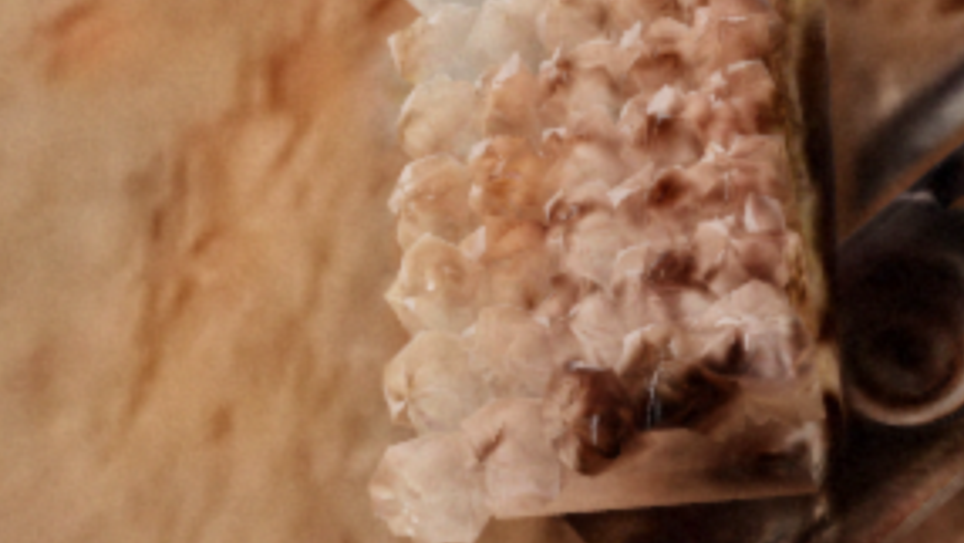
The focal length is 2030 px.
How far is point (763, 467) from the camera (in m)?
0.220
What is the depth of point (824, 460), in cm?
22.1
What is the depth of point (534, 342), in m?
0.220
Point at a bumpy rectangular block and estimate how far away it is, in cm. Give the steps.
Position in the image: (669, 102)
Endpoints: (395, 221), (835, 204)
Size in pixels = sqrt((835 - 395)**2 + (221 - 204)**2) = 440 px
True size ~ 5.2 cm
Depth = focal length * true size / size in pixels = 2030 * 5.2 / 440 = 24.0 cm
